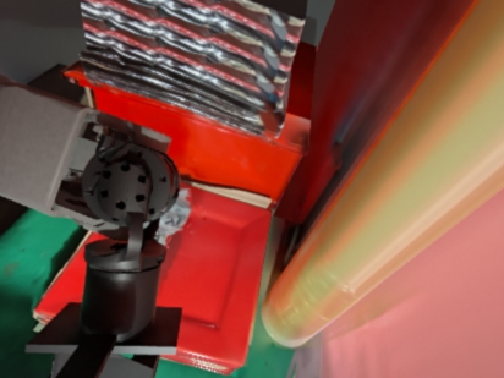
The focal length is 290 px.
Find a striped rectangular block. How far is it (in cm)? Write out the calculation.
Location: (143, 28)
Edge pixels: (81, 9), (287, 79)
Size in pixels = sqrt((287 - 81)^2 + (79 - 9)^2) = 218 px
Actual size ≈ 23.9 cm
Distance from the camera = focal length * actual size / size in pixels = 290 * 23.9 / 218 = 31.8 cm
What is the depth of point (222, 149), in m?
0.496
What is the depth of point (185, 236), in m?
0.477
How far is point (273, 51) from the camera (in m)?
0.313
